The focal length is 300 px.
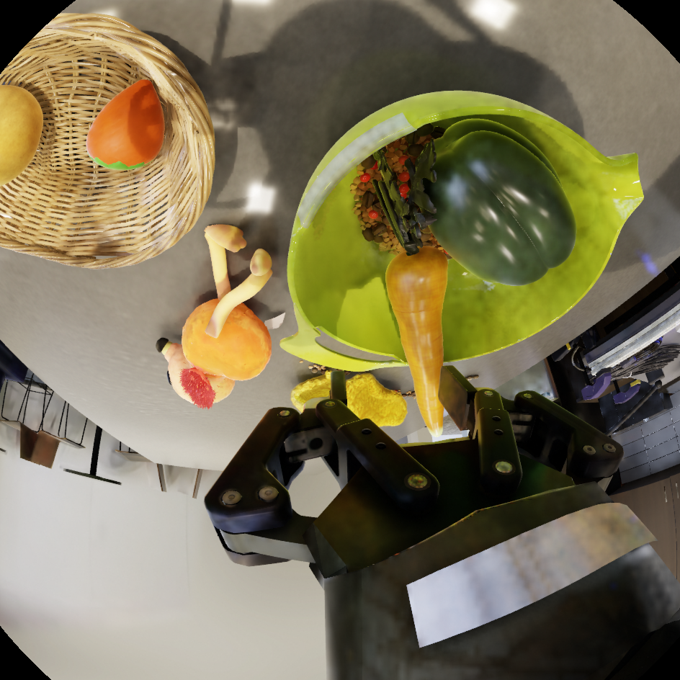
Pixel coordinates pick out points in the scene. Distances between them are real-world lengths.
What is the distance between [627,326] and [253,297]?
580 millimetres

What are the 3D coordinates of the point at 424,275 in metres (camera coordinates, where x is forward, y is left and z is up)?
(0.159, -0.046, 0.035)

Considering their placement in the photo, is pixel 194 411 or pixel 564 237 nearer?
pixel 564 237

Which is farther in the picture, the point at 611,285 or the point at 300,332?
the point at 611,285

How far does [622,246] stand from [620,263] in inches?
1.26

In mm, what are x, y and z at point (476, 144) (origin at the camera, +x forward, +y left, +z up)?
(104, -59, 85)

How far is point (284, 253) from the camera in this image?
0.242m

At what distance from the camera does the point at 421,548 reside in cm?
3.9

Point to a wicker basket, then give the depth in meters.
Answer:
(166,70), 0.069 meters

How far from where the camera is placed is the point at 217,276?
237 millimetres

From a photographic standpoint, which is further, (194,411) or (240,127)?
(194,411)

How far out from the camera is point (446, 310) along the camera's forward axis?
0.239 metres

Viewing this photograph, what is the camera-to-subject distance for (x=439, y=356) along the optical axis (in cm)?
19.4

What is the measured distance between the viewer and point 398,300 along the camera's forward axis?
17.4 cm

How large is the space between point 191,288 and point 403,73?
25.1 centimetres

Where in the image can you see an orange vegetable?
(408, 283)

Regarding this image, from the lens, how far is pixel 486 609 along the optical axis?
2.2cm

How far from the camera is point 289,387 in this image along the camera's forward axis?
48.8cm

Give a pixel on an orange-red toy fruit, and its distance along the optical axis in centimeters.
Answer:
(130, 131), 9.9 centimeters

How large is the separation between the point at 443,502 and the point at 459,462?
0.019 meters
